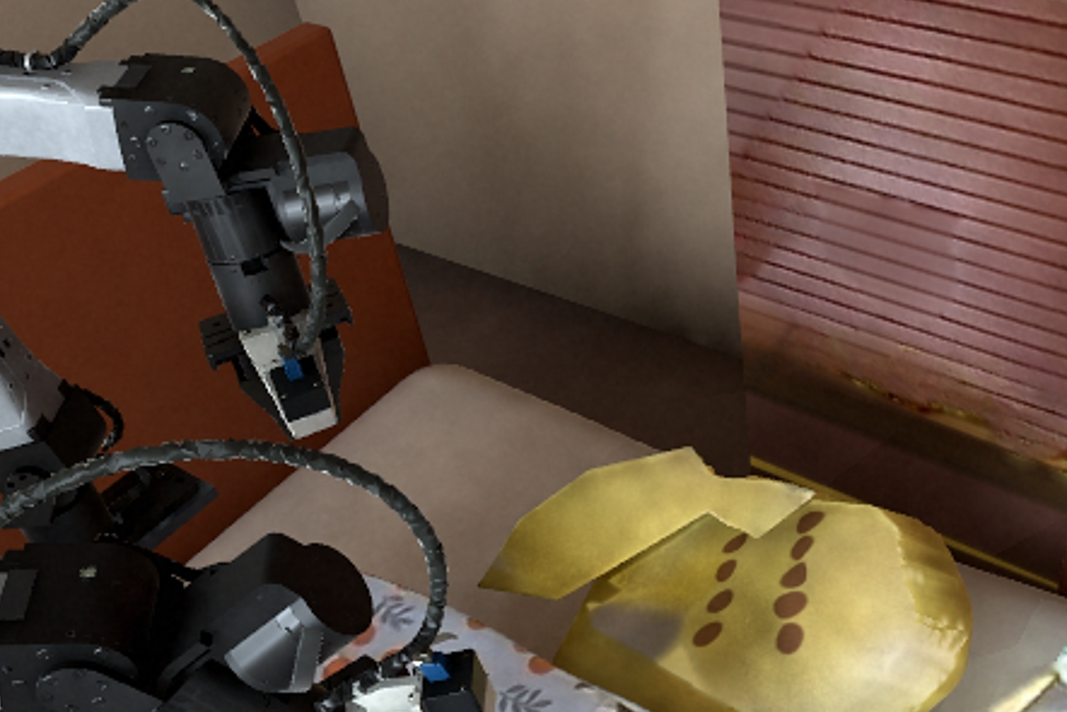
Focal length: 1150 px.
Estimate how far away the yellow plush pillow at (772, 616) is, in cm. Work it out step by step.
True size ≈ 41.1 cm
Endpoints: (510, 533), (962, 677)
Size in pixels = √((962 - 510)² + (677 - 533)²) = 474 px
Distance = focal length × true size / size in pixels = 1150 × 41.1 / 474 = 99.7 cm
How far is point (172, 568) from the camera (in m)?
0.638
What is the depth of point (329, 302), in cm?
82.9
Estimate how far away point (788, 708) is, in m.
0.929
